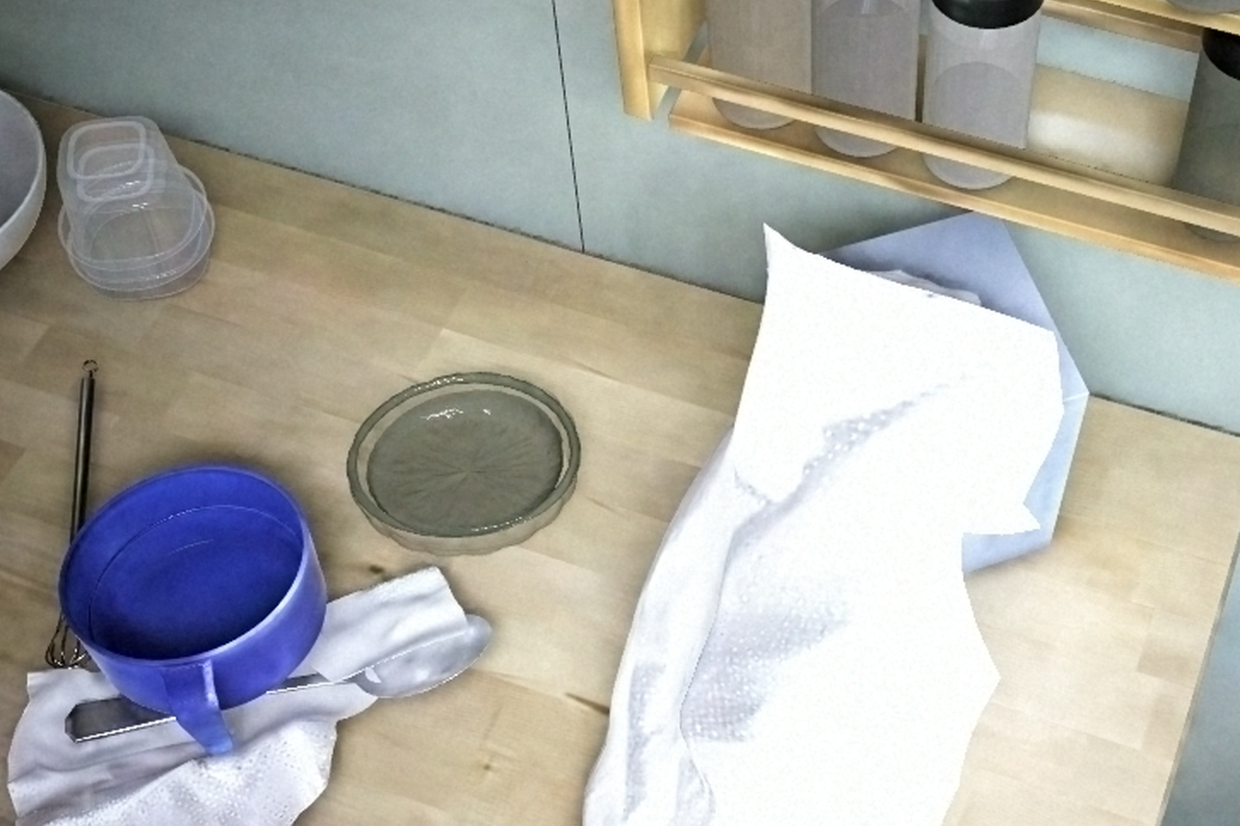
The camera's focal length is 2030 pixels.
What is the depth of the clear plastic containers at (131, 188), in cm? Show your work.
Actual size ≈ 8.2 cm
Edge pixels: (129, 116), (134, 279)
Apparent size = √((134 - 129)² + (279 - 116)²) = 163 px
Distance = focal length · actual size / apparent size = 2030 · 8.2 / 163 = 102.1 cm
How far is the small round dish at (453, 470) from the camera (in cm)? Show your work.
Actual size ≈ 11.0 cm
Edge pixels: (347, 463), (580, 463)
Apparent size = 580 - 347 = 233 px
Distance = focal length · actual size / apparent size = 2030 · 11.0 / 233 = 95.8 cm
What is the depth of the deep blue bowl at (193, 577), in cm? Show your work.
Actual size ≈ 11.0 cm
Edge pixels: (116, 688), (280, 486)
Apparent size = √((280 - 116)² + (688 - 486)²) = 260 px
Distance = focal length · actual size / apparent size = 2030 · 11.0 / 260 = 85.9 cm
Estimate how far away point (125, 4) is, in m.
1.039
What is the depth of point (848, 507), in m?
0.800
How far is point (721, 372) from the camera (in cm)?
100.9
